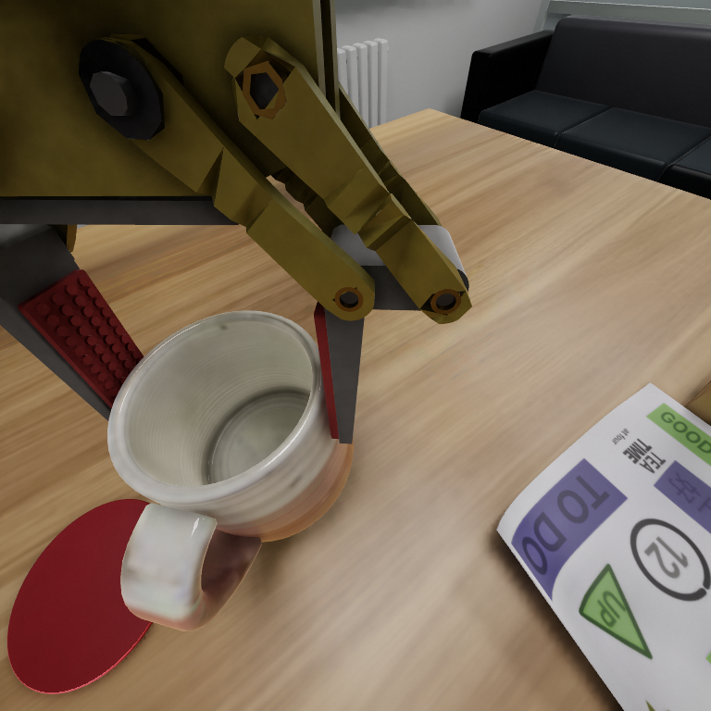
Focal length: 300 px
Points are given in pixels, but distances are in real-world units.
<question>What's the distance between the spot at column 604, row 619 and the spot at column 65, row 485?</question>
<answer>About 33.8 cm, straight-line.</answer>
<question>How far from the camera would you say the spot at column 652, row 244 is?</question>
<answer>32.3 cm or so.</answer>
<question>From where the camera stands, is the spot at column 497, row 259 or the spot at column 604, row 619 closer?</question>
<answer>The nearer one is the spot at column 604, row 619.</answer>
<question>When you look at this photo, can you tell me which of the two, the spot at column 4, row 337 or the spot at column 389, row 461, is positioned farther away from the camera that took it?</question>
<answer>Farther: the spot at column 4, row 337</answer>
